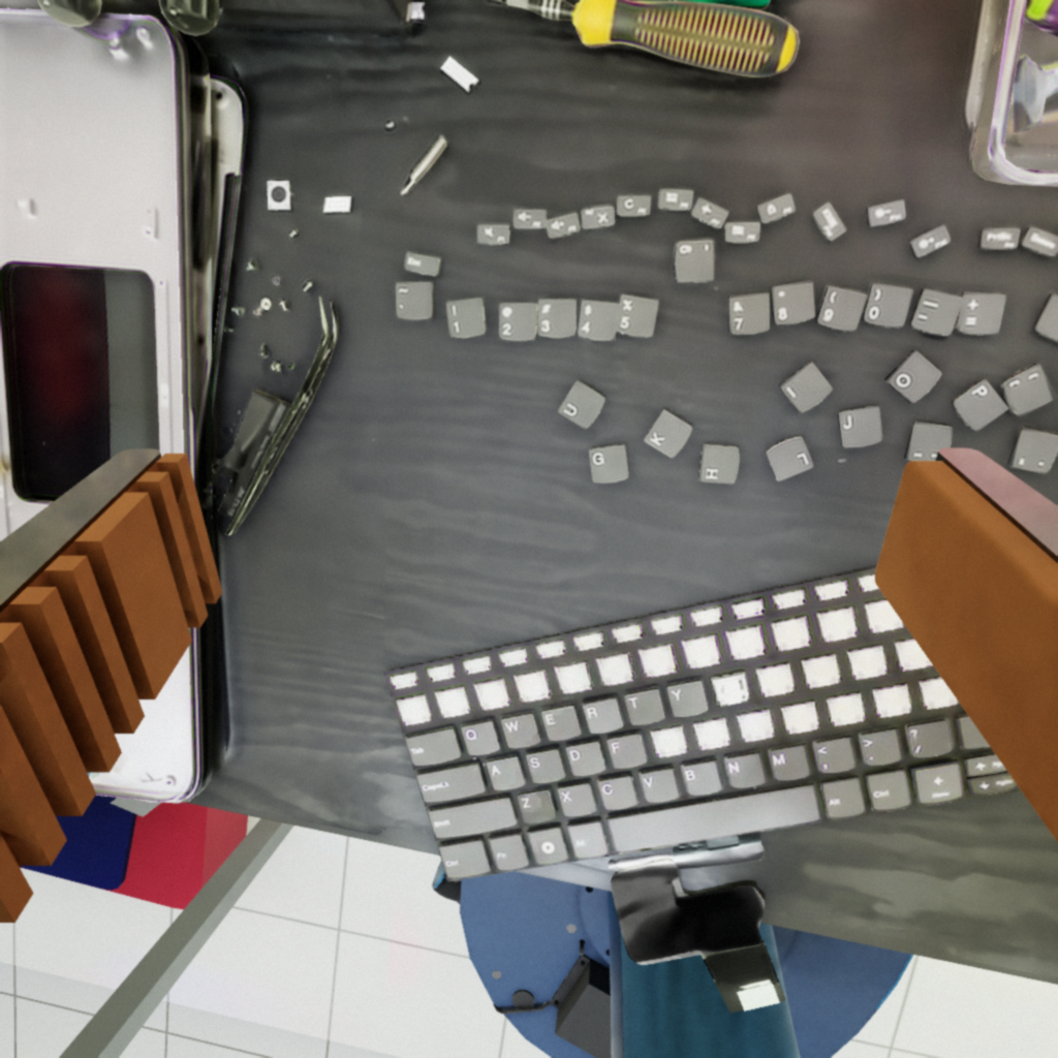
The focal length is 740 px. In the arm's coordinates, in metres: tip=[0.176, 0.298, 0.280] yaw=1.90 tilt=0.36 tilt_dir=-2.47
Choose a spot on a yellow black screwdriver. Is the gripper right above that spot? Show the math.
Yellow black screwdriver: at (773, 45)
Where the gripper would land: (607, 419)
Gap right in the picture ≈ 0.055 m
Gap up in the picture ≈ 0.130 m
Picture right, in the arm's axes = (cos(yaw), sin(yaw)) = (cos(1.90), sin(1.90)) = (-0.323, 0.946)
Picture up, in the arm's axes = (-sin(yaw), cos(yaw)) = (-0.946, -0.323)
Move = gap right · picture right + gap up · picture up = 0.055 · (-0.323, 0.946) + 0.130 · (-0.946, -0.323) = (-0.141, 0.010) m
Target = tip + move = (0.176, 0.298) + (-0.141, 0.010) = (0.035, 0.308) m
Length of the move = √((-0.141)² + 0.010²) = 0.141 m
Lined up (within 0.02 m)? 0.141 ≥ 0.02, so no
